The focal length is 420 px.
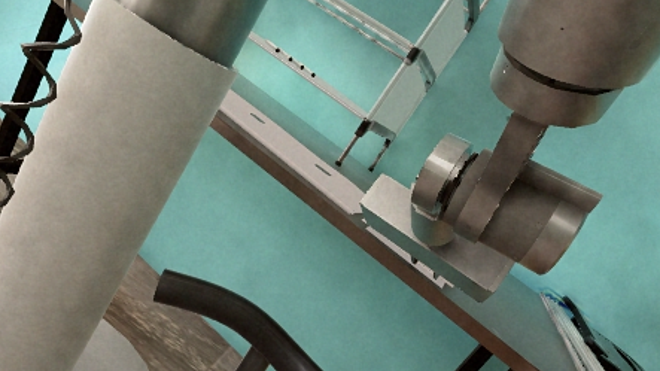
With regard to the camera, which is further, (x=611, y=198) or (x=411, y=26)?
(x=411, y=26)

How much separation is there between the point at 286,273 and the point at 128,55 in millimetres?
1026

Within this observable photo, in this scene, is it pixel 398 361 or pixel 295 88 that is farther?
pixel 295 88

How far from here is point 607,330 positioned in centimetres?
103.3

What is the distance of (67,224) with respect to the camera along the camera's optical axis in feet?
1.47

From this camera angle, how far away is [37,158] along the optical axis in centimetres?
44.0

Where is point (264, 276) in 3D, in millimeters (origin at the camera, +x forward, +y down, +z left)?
(1372, 305, 220)

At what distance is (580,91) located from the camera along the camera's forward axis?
19.6cm

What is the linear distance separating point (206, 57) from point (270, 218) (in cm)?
95.9

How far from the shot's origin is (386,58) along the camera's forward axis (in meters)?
1.23

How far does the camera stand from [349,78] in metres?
1.27

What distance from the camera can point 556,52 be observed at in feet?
0.60

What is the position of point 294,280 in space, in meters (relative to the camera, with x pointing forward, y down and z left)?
(1.334, 0.311, 0.117)

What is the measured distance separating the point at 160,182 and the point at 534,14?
0.41 metres

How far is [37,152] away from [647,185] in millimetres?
1209

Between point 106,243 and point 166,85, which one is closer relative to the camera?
point 166,85

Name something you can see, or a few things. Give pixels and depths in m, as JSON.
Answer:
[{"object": "black plastic panel", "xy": [610, 362], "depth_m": 0.763}, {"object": "slotted side panel", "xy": [237, 106], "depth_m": 0.854}]

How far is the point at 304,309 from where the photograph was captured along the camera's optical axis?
1.32 metres
